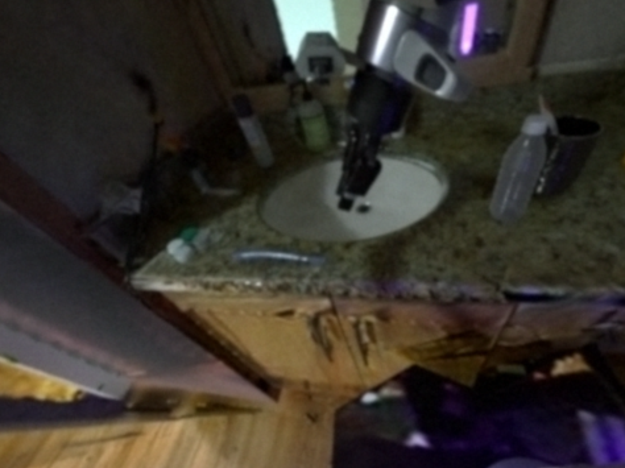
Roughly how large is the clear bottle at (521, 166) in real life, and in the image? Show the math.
True size ≈ 13.6 cm
Edge pixels: (503, 221), (532, 134)
Size in pixels = √((532 − 503)² + (221 − 134)²) = 92 px
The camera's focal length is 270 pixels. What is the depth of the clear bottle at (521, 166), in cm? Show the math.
Depth = focal length × true size ÷ size in pixels = 270 × 13.6 ÷ 92 = 39.9 cm
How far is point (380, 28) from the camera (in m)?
0.25
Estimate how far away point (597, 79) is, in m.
0.63
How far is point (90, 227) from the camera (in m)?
0.45
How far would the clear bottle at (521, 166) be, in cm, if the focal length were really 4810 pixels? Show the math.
Depth = focal length × true size ÷ size in pixels = 4810 × 13.6 ÷ 92 = 711.0 cm
